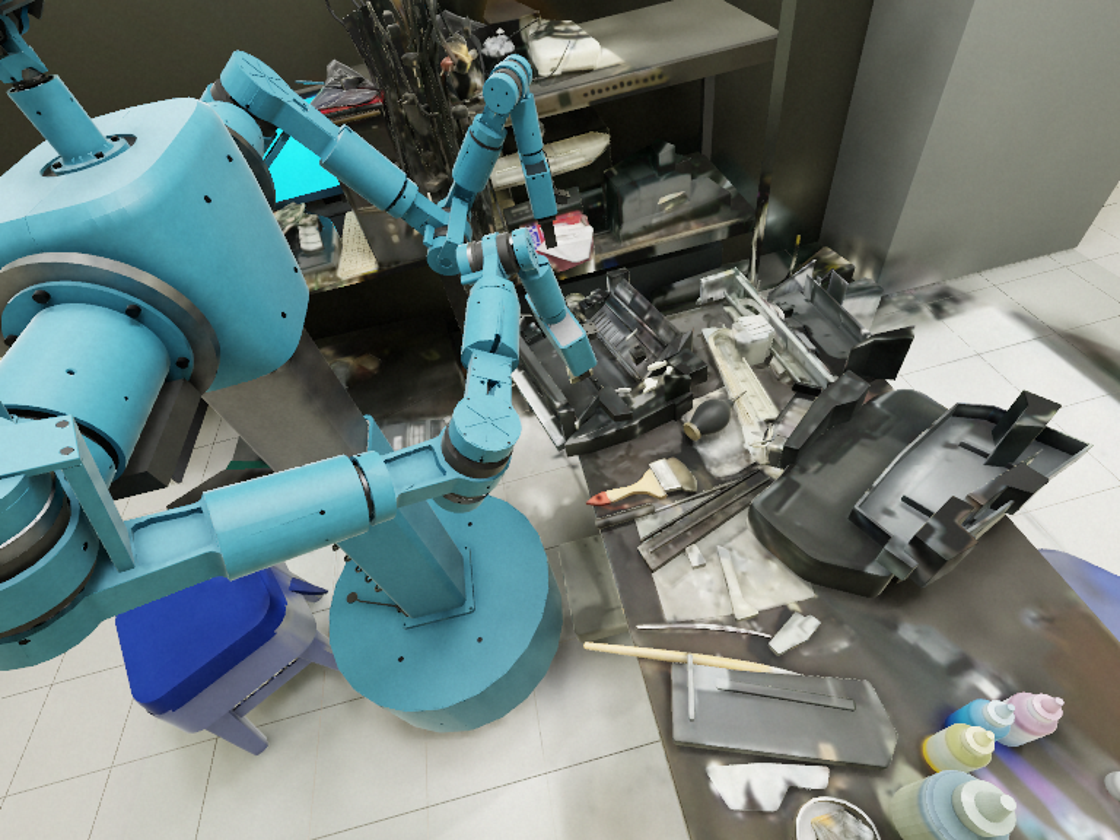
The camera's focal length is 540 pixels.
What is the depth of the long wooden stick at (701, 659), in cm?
69.9
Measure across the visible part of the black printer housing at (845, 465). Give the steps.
Physical span: about 31.6 cm
Endpoints: (814, 584), (868, 383)
Apparent span = sqrt((868 - 814)^2 + (584 - 383)^2) = 208 px
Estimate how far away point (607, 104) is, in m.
1.87
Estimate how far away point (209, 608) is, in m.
1.23
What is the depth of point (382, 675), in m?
1.21
